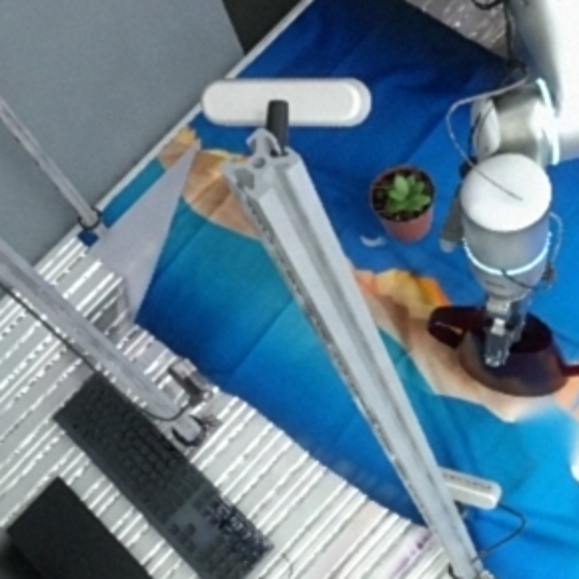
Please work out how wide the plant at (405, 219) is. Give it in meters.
around 0.11m
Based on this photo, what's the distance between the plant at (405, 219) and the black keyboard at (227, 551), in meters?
around 0.61m
